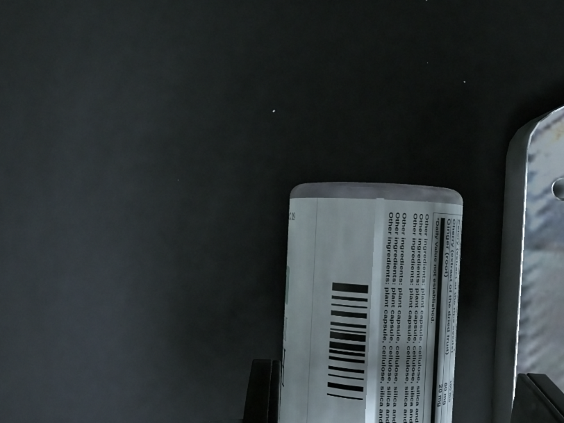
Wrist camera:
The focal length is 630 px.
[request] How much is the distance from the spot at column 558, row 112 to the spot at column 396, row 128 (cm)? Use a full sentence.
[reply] Between the spot at column 558, row 112 and the spot at column 396, row 128, the distance is 5 cm.
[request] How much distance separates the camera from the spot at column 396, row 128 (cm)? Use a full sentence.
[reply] From the viewpoint of this photo, the spot at column 396, row 128 is 21 cm away.
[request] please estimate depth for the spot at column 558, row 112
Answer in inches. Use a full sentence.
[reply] The spot at column 558, row 112 lies at roughly 8 in from the camera.
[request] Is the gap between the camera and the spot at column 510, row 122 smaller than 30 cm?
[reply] Yes.
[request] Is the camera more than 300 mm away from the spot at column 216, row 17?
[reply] No.
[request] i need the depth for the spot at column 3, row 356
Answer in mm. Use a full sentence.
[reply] Along the camera's viewing axis, the spot at column 3, row 356 is 211 mm out.
